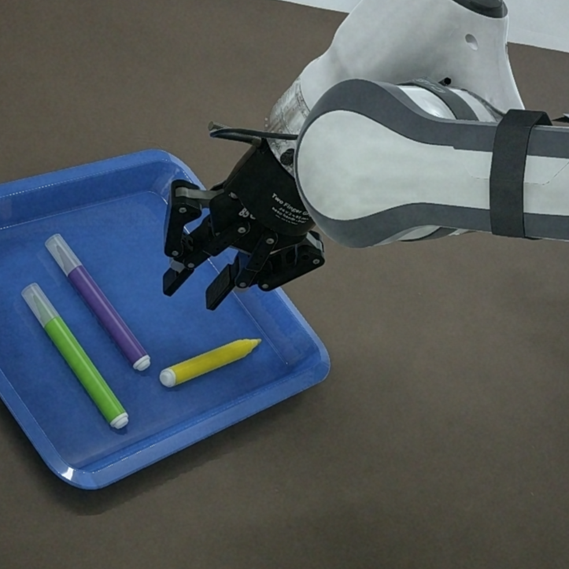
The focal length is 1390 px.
> Relative to the camera, is the purple pen @ (83, 286) nearer than the surface at (237, 7)? Reply YES or NO.
YES
> Relative to the camera, is the surface at (366, 90) nearer than the surface at (49, 357)? Reply YES or NO.
YES
> Relative to the camera, is the surface at (187, 294) nearer than the surface at (16, 464)? Reply YES or NO.
NO
